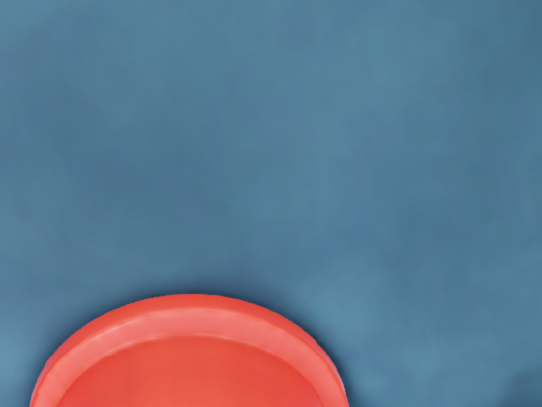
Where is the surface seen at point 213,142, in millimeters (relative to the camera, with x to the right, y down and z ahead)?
(-5, -5, 87)

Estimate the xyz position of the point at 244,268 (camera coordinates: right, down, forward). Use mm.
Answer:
(-2, 6, 93)

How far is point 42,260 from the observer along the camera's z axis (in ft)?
0.30

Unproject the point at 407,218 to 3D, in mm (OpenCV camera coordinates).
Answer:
(12, 1, 92)

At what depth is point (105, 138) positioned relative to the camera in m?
0.09

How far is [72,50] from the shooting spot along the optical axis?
0.08 metres

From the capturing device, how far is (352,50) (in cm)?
8.5

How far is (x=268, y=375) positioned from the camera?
9.0 cm

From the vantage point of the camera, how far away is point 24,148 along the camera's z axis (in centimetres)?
8.5

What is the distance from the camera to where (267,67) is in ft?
0.28

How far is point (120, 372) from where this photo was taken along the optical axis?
0.09m

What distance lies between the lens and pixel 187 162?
0.09 m
